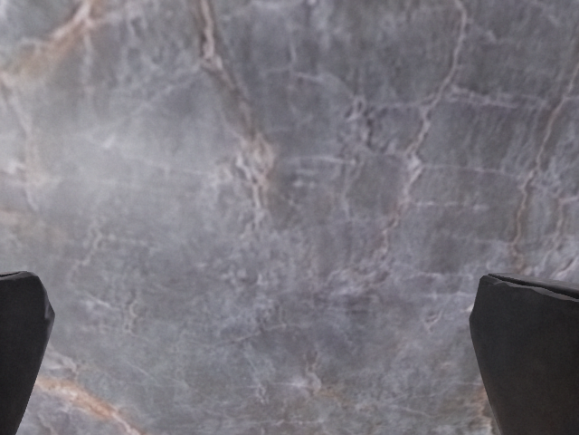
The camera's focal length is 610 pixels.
lateral correction for point (429,315): 48 mm to the right
point (141,256) left/right of gripper: Left
point (450,317) forward offset from the gripper tips along the approach axis: 53 mm
